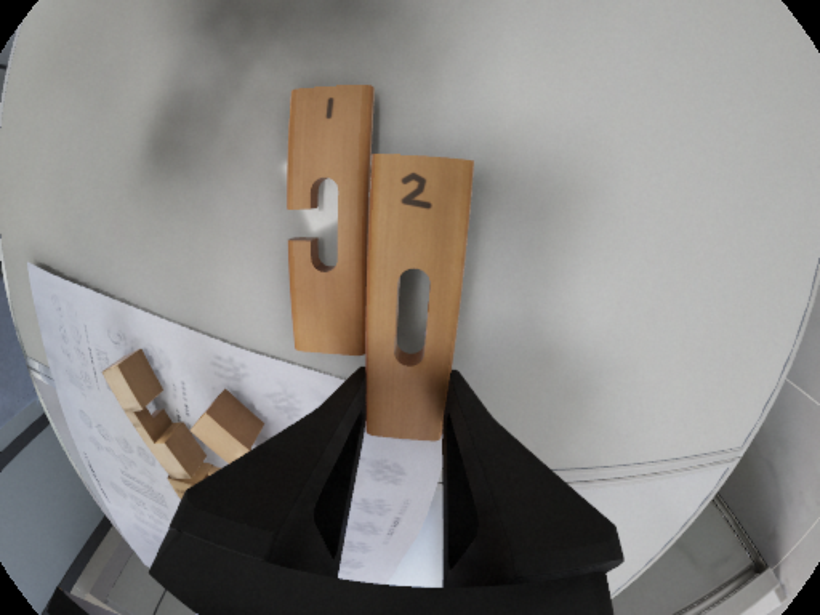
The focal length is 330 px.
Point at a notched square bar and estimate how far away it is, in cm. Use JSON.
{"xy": [164, 433], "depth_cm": 13.4}
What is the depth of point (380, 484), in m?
0.15
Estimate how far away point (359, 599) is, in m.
0.03
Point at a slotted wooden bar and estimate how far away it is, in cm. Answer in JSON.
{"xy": [404, 383], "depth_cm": 10.4}
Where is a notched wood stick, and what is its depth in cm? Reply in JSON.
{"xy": [225, 434], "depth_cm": 11.8}
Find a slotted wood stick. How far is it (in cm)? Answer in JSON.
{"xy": [330, 125], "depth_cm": 9.1}
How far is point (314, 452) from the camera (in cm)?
5.9
